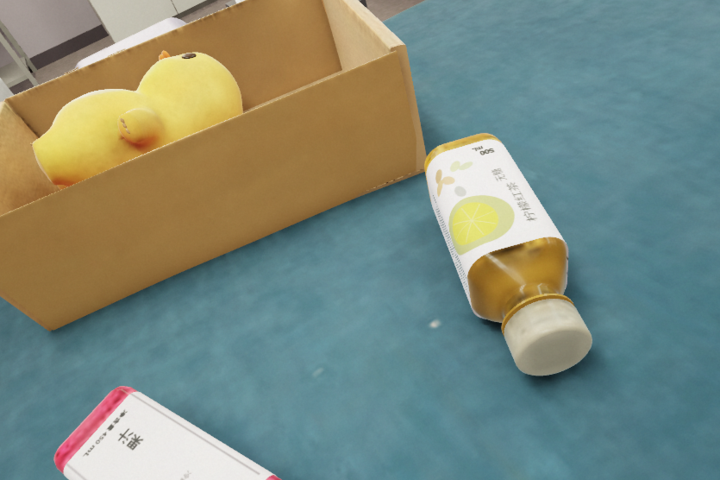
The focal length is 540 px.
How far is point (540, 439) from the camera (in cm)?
28.2
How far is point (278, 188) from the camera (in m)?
0.436
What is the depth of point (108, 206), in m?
0.400
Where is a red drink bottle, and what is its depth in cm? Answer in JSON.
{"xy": [195, 476], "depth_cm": 25.5}
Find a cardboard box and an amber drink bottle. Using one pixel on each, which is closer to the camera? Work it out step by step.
Cardboard box: at (323, 43), depth ≈ 61.8 cm
Amber drink bottle: at (507, 243), depth ≈ 30.1 cm
Comparison: 30.1 < 61.8
Closer to the camera: amber drink bottle
